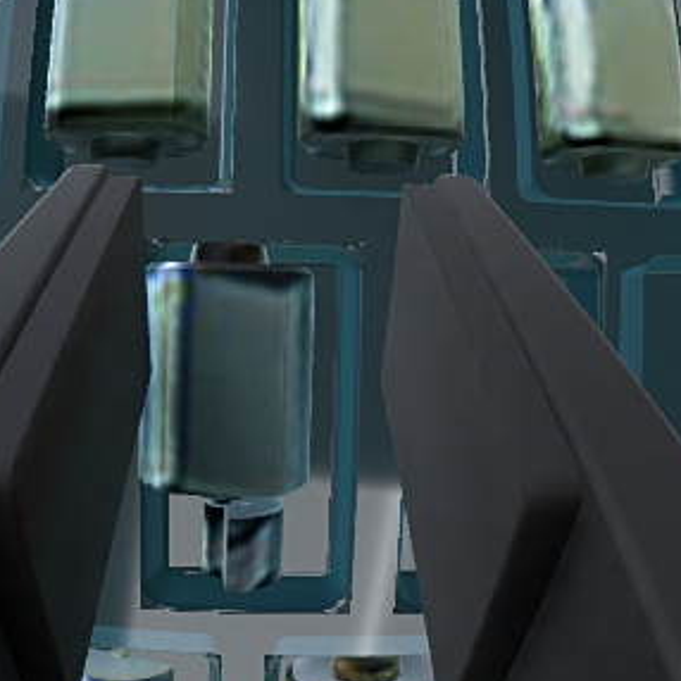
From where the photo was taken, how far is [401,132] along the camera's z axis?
0.081m

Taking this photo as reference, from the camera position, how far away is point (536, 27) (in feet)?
0.294

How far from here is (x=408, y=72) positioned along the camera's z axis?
8.1cm

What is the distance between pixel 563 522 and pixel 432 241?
0.091 feet

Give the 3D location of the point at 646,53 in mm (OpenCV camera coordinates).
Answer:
(39, -34, 83)

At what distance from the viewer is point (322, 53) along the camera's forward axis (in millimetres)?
81

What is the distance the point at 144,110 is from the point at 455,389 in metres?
0.050

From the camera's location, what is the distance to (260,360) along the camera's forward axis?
0.263ft

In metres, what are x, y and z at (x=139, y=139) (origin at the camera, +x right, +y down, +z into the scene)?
(-0.023, -0.023, 0.081)

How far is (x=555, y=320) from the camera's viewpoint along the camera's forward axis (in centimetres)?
4.7

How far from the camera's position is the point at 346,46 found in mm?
80

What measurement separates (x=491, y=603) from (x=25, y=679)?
1.12 inches

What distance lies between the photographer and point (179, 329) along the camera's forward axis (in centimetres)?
7.9

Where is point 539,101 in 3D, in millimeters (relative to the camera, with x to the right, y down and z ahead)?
(26, -30, 91)

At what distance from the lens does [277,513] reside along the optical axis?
0.085 metres
